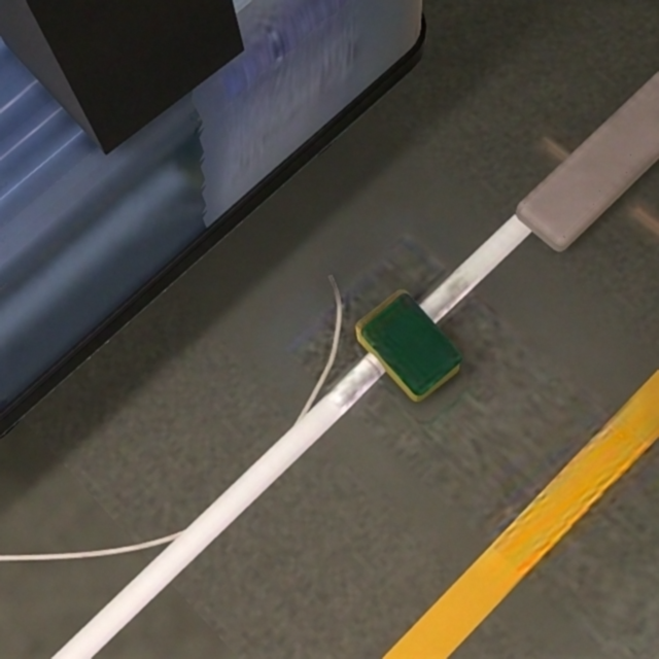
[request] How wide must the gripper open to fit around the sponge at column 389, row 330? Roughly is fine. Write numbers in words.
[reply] Seven centimetres
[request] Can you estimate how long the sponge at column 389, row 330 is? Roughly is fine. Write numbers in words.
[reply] Eleven centimetres
